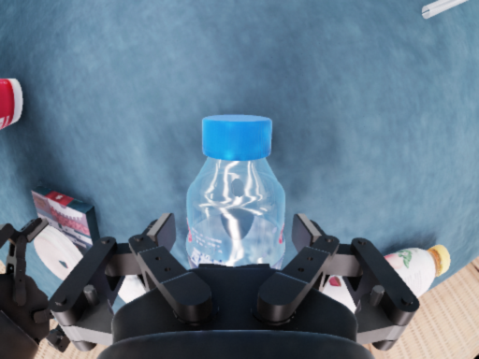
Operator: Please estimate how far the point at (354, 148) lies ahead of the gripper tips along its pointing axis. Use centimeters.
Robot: 1.1 centimeters along the approach axis.
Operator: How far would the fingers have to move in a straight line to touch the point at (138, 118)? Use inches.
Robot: It's 4.3 inches.
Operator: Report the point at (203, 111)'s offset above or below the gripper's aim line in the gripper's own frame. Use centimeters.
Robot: It's 8.1 centimeters up.
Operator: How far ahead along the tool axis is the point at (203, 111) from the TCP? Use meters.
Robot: Approximately 0.012 meters.
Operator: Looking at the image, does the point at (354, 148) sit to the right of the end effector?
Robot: Yes.
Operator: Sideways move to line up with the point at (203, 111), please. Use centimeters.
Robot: Estimate: 2.2 centimeters left.
